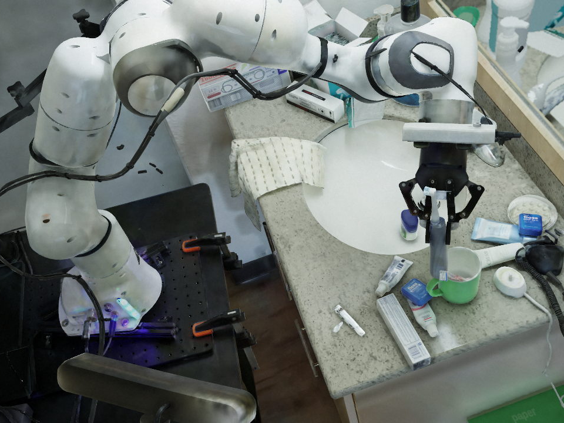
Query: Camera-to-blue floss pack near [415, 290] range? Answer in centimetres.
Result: 122 cm
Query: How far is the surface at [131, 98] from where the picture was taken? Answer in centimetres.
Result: 85 cm
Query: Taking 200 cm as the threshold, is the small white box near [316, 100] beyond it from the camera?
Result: no
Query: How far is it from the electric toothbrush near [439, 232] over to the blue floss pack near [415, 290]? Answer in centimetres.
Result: 21 cm
